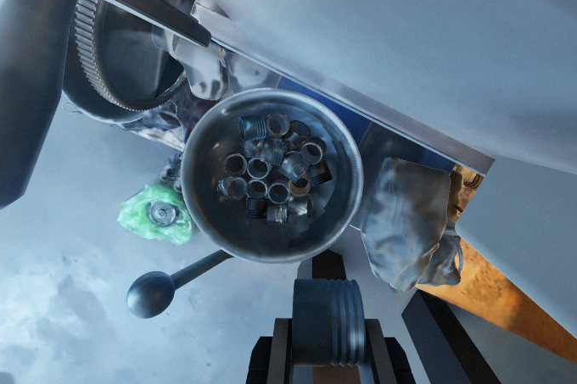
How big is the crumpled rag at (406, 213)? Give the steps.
True span ≈ 14.7 cm
Edge pixels: (399, 158), (417, 283)
Span in pixels = √((417 − 399)² + (283 − 158)²) = 126 px
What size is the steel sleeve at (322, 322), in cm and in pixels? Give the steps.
True span ≈ 2.5 cm
Edge pixels: (292, 322), (364, 322)
Span in pixels = 364 − 292 = 72 px
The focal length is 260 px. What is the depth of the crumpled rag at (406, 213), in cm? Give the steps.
Distance = focal length × true span ÷ span in pixels = 260 × 14.7 ÷ 126 = 30.3 cm
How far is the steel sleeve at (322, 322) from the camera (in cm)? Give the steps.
Distance = focal length × true span ÷ span in pixels = 260 × 2.5 ÷ 72 = 9.0 cm
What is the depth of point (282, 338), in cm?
8.9
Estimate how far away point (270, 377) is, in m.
0.078
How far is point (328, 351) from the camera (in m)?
0.087
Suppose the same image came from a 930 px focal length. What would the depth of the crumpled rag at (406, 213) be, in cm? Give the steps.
Distance = focal length × true span ÷ span in pixels = 930 × 14.7 ÷ 126 = 108.5 cm
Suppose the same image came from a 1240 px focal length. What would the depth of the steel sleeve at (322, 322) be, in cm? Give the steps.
Distance = focal length × true span ÷ span in pixels = 1240 × 2.5 ÷ 72 = 43.1 cm
